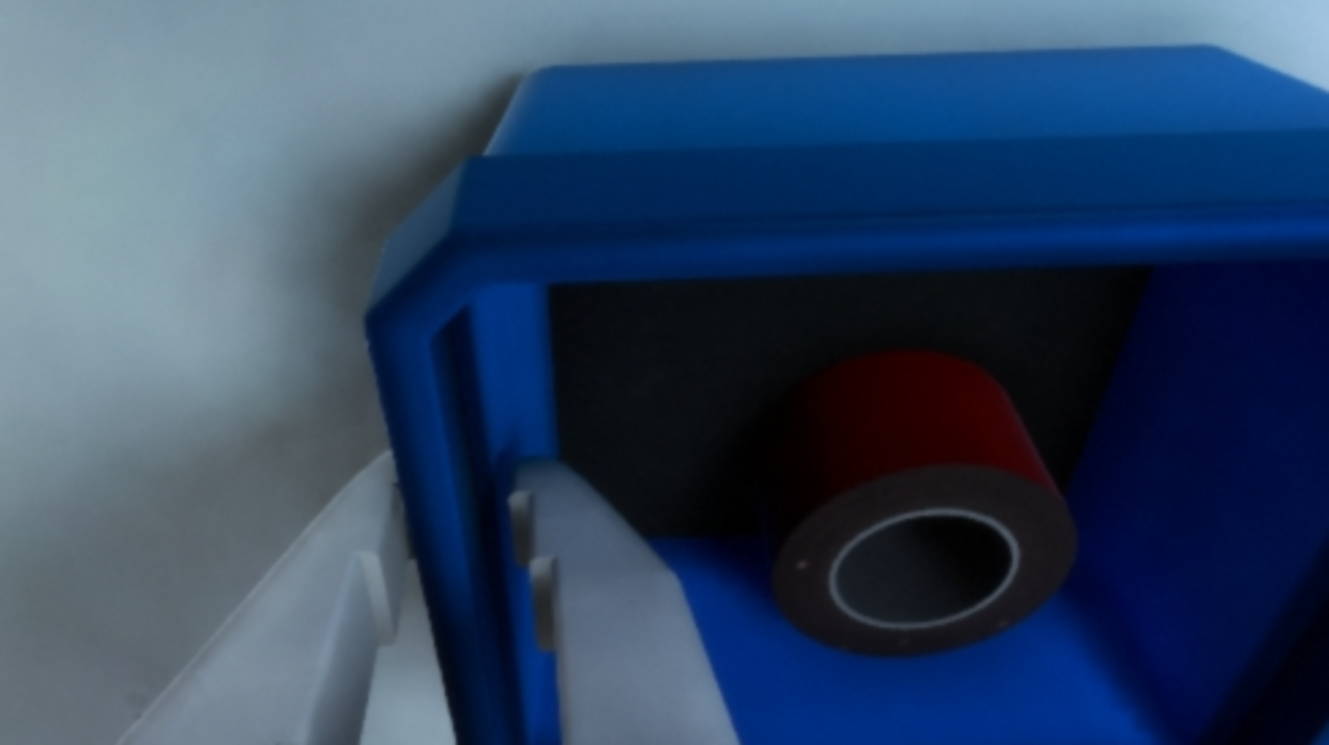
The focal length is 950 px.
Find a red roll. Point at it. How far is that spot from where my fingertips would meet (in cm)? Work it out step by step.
Where the fingertips would meet: at (573, 463), depth ≈ 11.0 cm
Red roll: at (891, 560), depth ≈ 15.8 cm
Forward = object depth - fingertip depth = 15.8 - 11.0 = 4.8 cm
Right of the fingertips ≈ 5.2 cm
Down from the fingertips ≈ 2.5 cm
Straight-line distance = sqrt(forward^2 + right^2 + down^2) = sqrt(4.8^2 + 5.2^2 + 2.5^2) = 7.5 cm
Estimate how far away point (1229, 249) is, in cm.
7.5
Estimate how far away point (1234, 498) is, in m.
0.129
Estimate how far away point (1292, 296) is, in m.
0.116
